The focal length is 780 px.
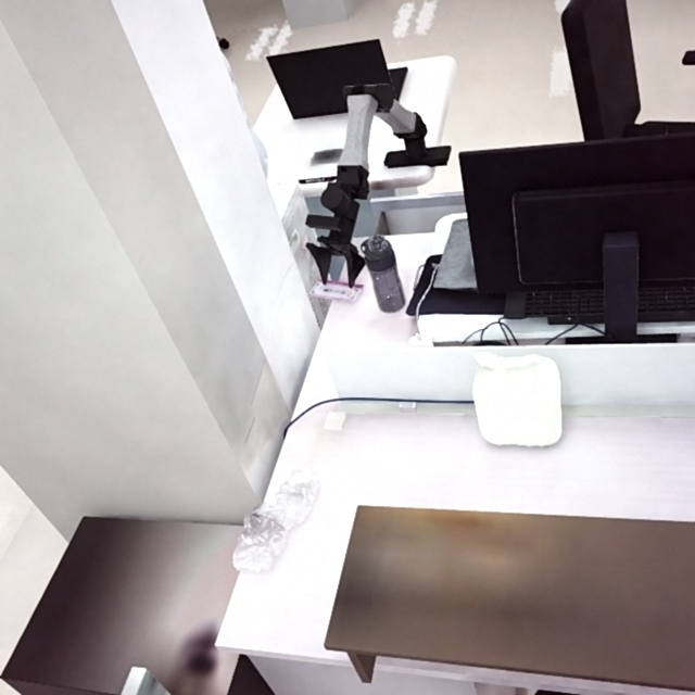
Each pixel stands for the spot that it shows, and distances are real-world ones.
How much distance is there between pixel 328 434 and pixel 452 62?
170.3 centimetres

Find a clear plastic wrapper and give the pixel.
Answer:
[292,496]

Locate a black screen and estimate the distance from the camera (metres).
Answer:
[328,74], 2.531 metres

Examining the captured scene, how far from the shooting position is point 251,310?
158.2 cm

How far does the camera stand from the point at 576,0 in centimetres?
210.8

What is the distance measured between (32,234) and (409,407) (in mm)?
798

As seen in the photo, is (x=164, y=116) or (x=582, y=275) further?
(x=582, y=275)

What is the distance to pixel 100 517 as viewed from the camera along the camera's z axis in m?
1.765

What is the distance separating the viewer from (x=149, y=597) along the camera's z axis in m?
1.579

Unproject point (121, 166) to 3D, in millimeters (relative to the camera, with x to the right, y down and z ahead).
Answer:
(-338, -270, 1160)

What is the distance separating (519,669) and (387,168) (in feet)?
5.281

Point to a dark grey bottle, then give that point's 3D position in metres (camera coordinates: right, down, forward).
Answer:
(386, 294), at (0.090, -0.123, 1.818)

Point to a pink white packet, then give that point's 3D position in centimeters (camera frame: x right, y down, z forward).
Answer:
(319, 289), at (-7.1, -14.9, 198.6)

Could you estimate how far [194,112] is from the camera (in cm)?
137.6

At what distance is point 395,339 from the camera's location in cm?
179.3

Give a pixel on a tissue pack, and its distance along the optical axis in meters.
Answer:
[510,397], 1.390 meters

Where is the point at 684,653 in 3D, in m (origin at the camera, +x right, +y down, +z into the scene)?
(0.446, 0.405, 1.028)

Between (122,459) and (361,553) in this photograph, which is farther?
(122,459)

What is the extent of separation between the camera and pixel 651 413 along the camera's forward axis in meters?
1.473

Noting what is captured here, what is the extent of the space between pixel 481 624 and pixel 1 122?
3.166 feet

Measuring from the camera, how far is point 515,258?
60.46 inches

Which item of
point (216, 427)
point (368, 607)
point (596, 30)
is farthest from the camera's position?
point (596, 30)
